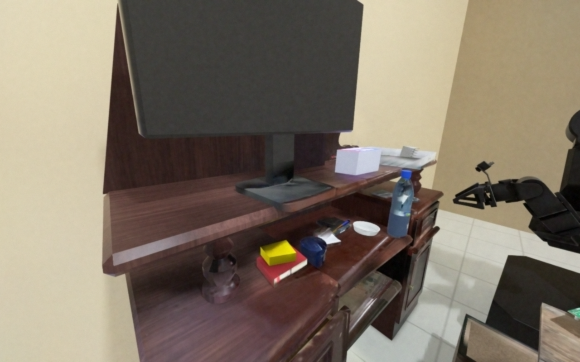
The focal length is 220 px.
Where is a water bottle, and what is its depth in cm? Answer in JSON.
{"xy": [403, 199], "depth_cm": 72.6}
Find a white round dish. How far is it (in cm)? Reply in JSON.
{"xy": [359, 226], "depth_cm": 83.3}
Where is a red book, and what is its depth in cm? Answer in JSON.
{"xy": [283, 273], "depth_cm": 42.5}
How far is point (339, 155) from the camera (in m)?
0.651
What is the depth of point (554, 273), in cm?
101.3
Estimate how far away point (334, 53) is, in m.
0.513
